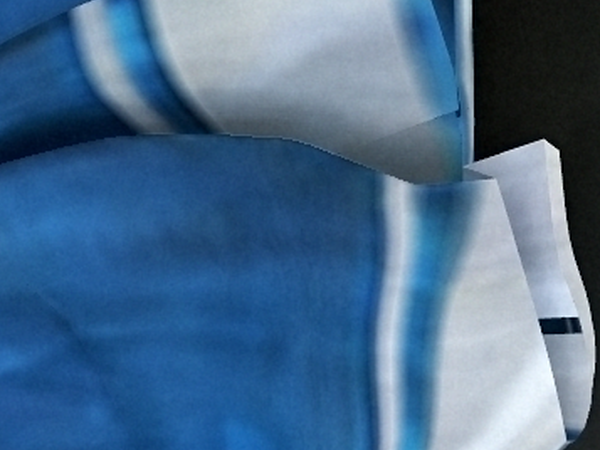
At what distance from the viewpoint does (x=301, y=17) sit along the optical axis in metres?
0.050

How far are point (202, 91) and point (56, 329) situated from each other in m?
0.036

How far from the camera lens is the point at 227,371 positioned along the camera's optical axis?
0.060 meters

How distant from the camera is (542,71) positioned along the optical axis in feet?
0.289

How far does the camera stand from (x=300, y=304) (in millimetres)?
55

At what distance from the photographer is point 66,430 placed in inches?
2.31

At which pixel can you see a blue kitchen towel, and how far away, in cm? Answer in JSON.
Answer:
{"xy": [268, 385], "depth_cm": 5.9}

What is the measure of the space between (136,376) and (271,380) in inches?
0.72

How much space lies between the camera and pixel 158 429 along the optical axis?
0.204 ft

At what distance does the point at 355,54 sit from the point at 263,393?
0.137ft

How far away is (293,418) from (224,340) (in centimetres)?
1.3

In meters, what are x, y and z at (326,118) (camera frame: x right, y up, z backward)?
(0.003, 0.012, -0.056)

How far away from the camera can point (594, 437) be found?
9.8cm

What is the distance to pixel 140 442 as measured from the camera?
0.204 feet

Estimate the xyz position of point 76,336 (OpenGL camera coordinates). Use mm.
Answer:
(-30, -14, -61)

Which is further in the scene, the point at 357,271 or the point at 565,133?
the point at 565,133
